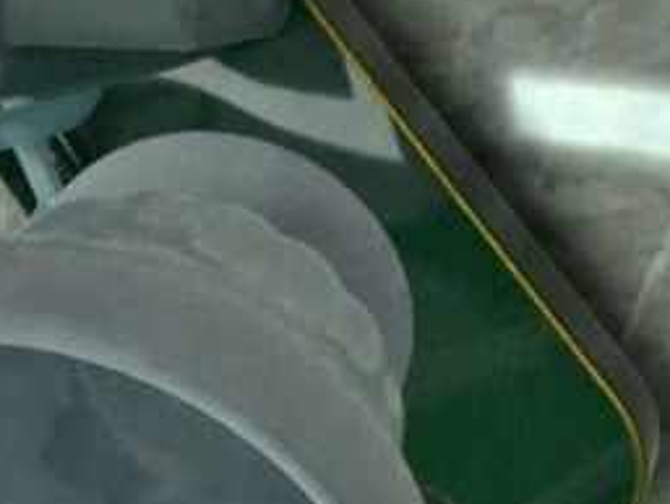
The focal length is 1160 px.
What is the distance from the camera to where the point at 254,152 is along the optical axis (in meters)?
0.194

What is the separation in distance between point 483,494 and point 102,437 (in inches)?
7.86

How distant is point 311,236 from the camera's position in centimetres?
19.5

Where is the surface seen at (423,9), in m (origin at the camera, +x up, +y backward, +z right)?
(0.068, -0.326, 0.025)

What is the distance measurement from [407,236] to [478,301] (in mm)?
30

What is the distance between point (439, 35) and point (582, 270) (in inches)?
3.03

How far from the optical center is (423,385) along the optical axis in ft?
1.222

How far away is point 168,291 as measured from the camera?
0.383 ft

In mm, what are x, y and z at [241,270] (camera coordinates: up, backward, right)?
(-2, -141, -11)

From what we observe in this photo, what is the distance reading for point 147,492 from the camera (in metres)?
0.198

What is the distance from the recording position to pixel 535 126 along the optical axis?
313 mm

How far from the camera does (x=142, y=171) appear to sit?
0.197 meters

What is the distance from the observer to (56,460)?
19.6 cm

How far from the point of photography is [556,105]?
0.306 metres

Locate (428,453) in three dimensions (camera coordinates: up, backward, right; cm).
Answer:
(-6.7, -38.2, 3.2)
